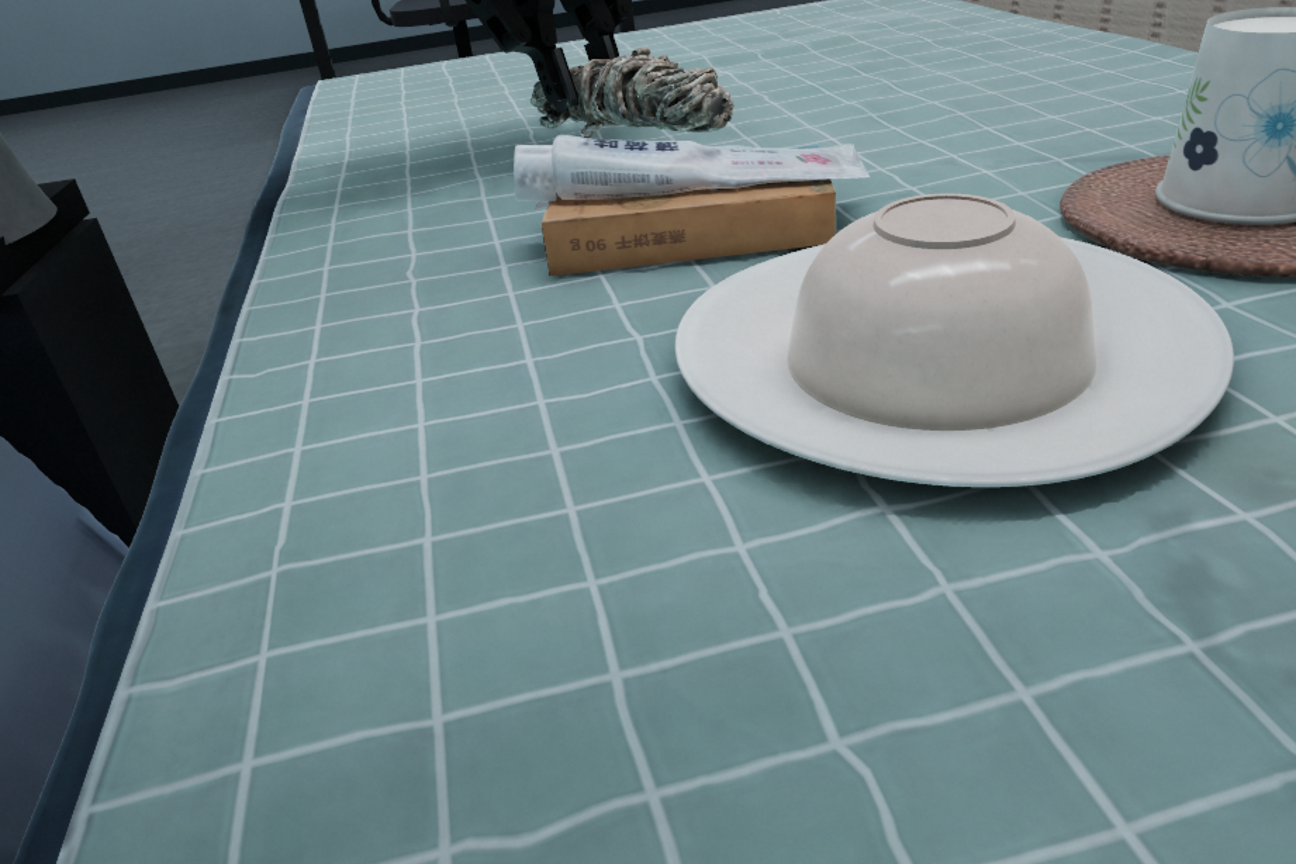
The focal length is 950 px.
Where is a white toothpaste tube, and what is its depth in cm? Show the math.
Position in the image: (670, 165)
Endpoints: (553, 167), (865, 167)
Size in the image = 865 - 553 = 312 px
True size: about 16.3 cm
Depth = focal length * true size / size in the image = 950 * 16.3 / 312 = 49.6 cm
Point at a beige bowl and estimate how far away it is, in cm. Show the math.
Position in the image: (987, 334)
Endpoints: (793, 312), (1093, 312)
Size in the image = 1093 - 793 = 300 px
True size: about 10.5 cm
Depth = focal length * true size / size in the image = 950 * 10.5 / 300 = 33.2 cm
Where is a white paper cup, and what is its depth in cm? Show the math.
Position in the image: (1234, 99)
Endpoints: (1238, 223), (1268, 7)
Size in the image = sqrt((1268 - 1238)^2 + (223 - 7)^2) = 218 px
True size: about 10.4 cm
Depth = focal length * true size / size in the image = 950 * 10.4 / 218 = 45.3 cm
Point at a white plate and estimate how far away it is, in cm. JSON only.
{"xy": [1181, 376], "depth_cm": 32.7}
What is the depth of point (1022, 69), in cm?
74.5
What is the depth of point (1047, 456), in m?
0.298
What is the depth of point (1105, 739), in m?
0.221
